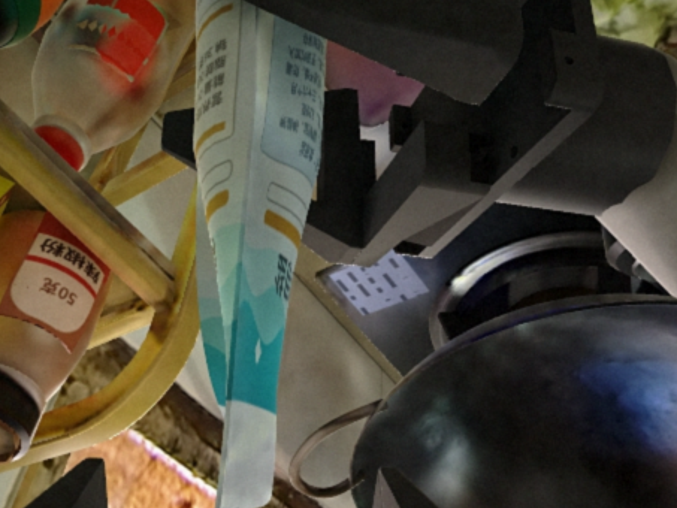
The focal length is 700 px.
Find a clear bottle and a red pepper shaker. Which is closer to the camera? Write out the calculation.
Clear bottle: at (136, 9), depth ≈ 43.3 cm
Red pepper shaker: at (30, 277), depth ≈ 28.0 cm
Comparison: 28.0 < 43.3
Closer to the camera: red pepper shaker
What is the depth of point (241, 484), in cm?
14.9
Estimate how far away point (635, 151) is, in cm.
20.6
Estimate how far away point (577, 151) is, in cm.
20.4
